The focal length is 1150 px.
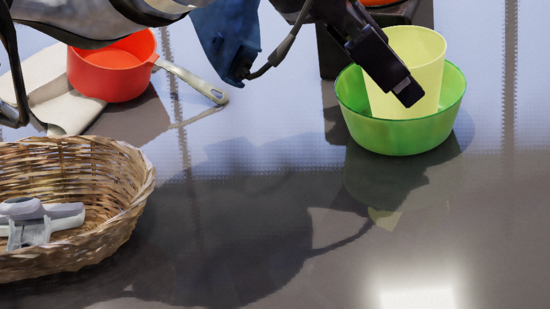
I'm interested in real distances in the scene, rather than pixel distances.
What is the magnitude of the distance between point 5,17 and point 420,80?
49.2 cm

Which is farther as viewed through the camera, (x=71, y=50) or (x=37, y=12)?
(x=71, y=50)

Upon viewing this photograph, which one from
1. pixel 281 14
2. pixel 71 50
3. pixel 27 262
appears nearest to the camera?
pixel 27 262

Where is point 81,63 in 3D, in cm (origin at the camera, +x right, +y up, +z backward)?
(-18.7, 8.8, -110.8)

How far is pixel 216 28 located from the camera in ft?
2.995

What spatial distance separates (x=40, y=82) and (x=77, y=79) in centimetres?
5.6

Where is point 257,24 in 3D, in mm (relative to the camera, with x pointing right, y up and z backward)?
(-14, 102, -897)

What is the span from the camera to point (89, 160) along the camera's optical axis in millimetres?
992

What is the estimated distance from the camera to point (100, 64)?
1.170m

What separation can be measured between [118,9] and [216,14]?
5.16 inches

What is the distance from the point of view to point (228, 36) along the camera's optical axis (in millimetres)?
888

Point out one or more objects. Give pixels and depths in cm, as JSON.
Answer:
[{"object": "wicker basket", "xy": [86, 245], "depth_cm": 89.3}, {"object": "red container", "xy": [113, 71], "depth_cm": 110.4}]

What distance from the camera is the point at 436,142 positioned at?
1016 mm

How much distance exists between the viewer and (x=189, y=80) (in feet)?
3.676

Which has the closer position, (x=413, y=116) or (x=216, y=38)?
(x=216, y=38)

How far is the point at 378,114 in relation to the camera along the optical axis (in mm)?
1021

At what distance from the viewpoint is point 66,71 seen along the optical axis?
114.9 cm

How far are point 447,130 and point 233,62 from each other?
23.6 cm
